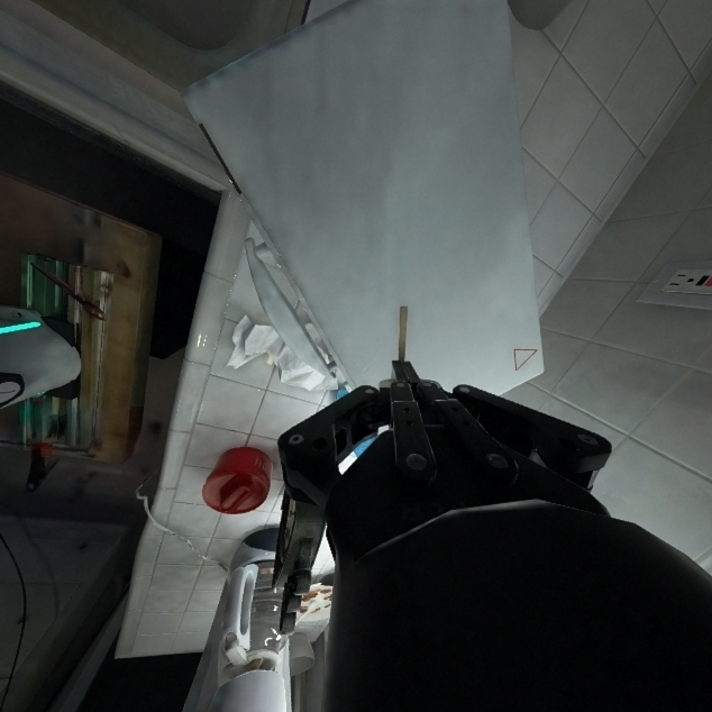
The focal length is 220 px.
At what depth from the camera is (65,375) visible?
425mm

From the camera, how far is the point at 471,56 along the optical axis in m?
0.153

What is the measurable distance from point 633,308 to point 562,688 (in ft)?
1.783

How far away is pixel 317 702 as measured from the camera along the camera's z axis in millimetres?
726

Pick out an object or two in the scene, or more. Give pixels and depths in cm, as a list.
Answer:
- red round container [220, 493]: 43.0 cm
- dark table clock [293, 540]: 32.9 cm

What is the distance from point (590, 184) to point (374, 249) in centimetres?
50.6

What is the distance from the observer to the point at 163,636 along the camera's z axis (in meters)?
0.664

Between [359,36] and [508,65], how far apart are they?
10.8cm

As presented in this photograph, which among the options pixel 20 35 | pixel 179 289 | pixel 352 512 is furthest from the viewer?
pixel 179 289

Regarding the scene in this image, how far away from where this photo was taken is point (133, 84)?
257 mm

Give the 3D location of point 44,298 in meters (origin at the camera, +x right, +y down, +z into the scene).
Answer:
(-0.558, -0.104, 0.392)

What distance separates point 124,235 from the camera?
1.367 feet

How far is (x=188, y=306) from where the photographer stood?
2.917ft

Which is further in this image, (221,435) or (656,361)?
(221,435)

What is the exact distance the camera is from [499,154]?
7.00 inches

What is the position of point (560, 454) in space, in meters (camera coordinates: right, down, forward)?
(0.073, 0.035, 0.079)

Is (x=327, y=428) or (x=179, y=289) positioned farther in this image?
(x=179, y=289)

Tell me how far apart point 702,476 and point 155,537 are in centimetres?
95.0
